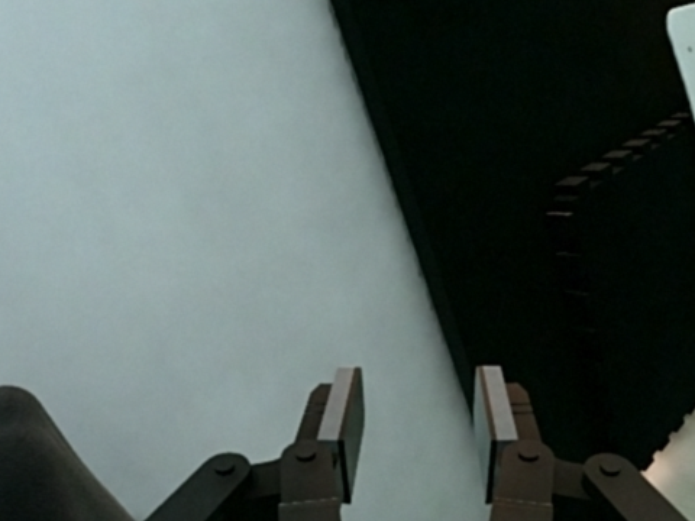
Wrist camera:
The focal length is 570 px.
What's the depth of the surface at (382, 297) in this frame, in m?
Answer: Roughly 0.700 meters.
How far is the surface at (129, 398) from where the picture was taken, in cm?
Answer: 52.3 centimeters or so.
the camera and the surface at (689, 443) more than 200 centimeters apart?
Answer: nope
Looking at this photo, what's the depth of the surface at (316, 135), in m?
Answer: It's 0.633 meters away.
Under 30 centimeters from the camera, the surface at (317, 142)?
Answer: nope
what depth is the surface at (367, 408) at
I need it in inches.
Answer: The depth is 27.3 inches.
